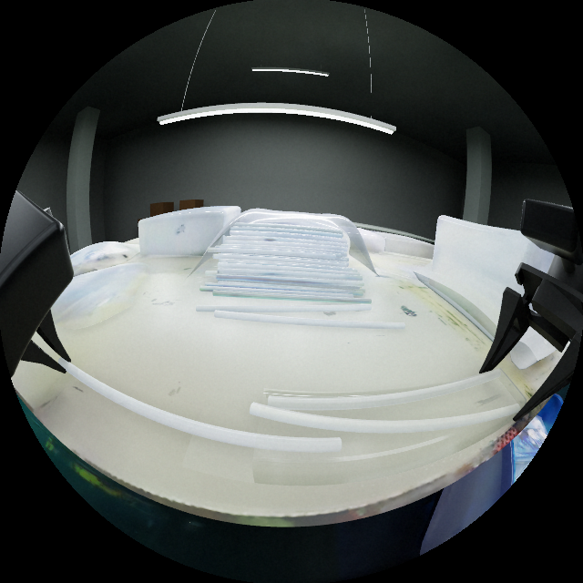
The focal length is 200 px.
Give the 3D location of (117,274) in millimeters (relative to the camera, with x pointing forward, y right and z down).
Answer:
(249, -291, -28)

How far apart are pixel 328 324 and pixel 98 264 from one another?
1.506 feet

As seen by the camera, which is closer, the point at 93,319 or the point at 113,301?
the point at 93,319

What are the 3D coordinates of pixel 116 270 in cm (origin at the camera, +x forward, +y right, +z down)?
(27.2, -32.1, -3.9)

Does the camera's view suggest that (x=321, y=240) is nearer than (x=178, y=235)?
Yes

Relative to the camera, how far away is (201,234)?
0.402 meters

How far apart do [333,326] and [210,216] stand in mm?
342

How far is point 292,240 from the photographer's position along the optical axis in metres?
0.334

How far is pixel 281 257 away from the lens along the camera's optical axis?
306mm

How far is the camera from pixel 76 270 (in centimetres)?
24.0

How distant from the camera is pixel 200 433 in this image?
0.074m

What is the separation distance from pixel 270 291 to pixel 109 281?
0.252 metres

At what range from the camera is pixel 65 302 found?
0.495 feet

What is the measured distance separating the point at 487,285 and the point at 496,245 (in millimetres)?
59

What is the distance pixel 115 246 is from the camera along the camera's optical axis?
1.169 feet

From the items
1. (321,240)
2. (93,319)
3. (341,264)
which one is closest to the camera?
(93,319)

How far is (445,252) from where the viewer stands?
0.290 metres
